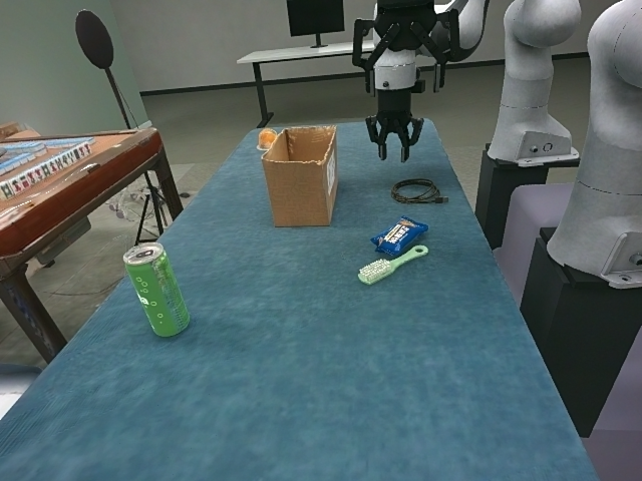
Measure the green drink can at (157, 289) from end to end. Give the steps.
True span ≈ 15.0 cm
Endpoints: (140, 244), (174, 335)
Apparent span = √((174 - 140)² + (335 - 244)²) = 97 px
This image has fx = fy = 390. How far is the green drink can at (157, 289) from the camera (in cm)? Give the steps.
Depth = focal length · true span / apparent span = 390 · 15.0 / 97 = 60.3 cm
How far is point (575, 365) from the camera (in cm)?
72.7
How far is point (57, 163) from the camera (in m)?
1.393
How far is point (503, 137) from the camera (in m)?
1.041
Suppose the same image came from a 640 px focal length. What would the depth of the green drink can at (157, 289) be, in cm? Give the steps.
Depth = focal length · true span / apparent span = 640 · 15.0 / 97 = 99.0 cm
